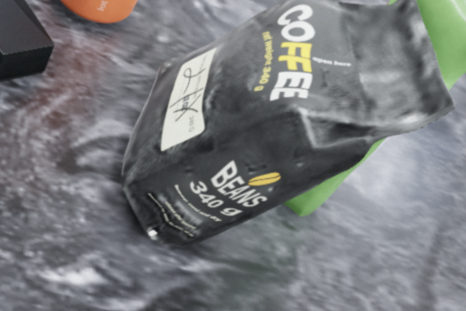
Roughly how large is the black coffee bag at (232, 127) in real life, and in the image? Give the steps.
Physical span: about 21.5 cm
Edges: (121, 184), (425, 29)
Apparent span = sqrt((425 - 121)^2 + (184 - 29)^2) = 341 px
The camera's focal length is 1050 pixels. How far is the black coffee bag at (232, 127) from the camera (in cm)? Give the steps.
Depth = focal length * physical span / apparent span = 1050 * 21.5 / 341 = 66.2 cm
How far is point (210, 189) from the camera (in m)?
0.64
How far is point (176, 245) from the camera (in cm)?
67.6
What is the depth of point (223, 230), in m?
0.67
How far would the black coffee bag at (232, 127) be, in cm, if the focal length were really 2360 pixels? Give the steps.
Depth = focal length * physical span / apparent span = 2360 * 21.5 / 341 = 148.8 cm
